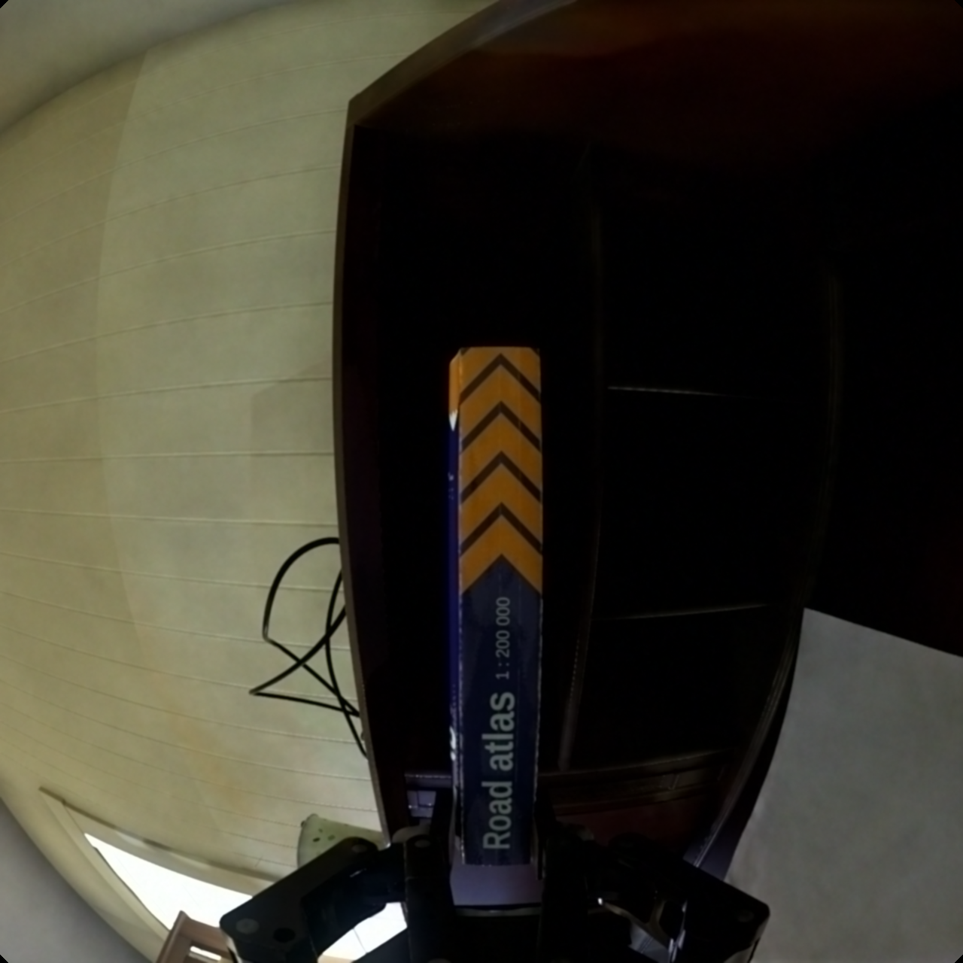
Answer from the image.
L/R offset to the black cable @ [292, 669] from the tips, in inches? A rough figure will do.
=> Left 5 inches
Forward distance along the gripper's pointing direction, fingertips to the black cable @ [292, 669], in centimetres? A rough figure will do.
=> 9 centimetres
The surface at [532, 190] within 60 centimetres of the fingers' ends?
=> Yes
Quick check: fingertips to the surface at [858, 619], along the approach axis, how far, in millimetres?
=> 7 millimetres
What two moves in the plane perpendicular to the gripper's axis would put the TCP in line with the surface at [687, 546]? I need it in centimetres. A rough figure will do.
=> Right 15 centimetres, up 10 centimetres
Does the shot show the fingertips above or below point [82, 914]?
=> Above
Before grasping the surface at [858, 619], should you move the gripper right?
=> Yes
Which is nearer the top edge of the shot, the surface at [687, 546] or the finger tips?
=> The surface at [687, 546]
